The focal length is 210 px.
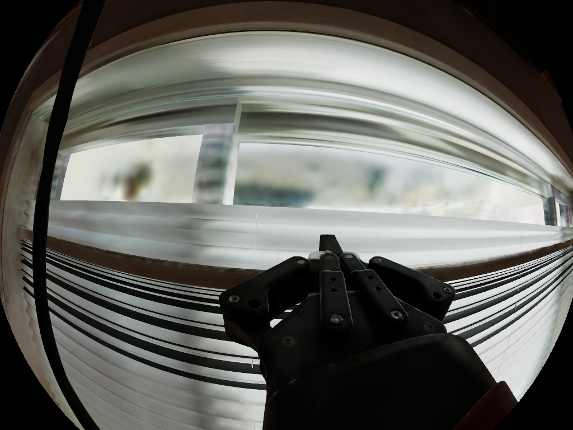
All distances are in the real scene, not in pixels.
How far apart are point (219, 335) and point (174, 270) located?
7.3 cm

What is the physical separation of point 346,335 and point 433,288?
0.201 feet

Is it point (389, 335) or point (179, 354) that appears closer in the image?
point (389, 335)

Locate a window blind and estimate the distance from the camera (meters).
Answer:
(181,275), 0.158 meters

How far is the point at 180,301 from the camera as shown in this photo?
6.64 inches

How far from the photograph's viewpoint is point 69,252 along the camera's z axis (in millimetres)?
153

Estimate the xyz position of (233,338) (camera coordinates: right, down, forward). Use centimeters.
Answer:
(-2.6, 6.0, 8.5)

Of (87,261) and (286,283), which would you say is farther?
(87,261)

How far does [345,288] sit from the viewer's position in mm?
86

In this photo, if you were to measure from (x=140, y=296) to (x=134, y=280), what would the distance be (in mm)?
17

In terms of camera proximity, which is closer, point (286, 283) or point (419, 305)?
point (419, 305)

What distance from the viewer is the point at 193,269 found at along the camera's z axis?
159 millimetres

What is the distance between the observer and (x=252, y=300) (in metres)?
0.084

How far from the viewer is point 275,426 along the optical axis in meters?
0.030

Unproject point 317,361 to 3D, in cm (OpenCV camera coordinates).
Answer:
(1.0, 4.9, 5.6)

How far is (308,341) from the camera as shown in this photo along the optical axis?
0.065m

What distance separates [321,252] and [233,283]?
0.077m

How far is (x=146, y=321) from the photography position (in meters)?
0.155
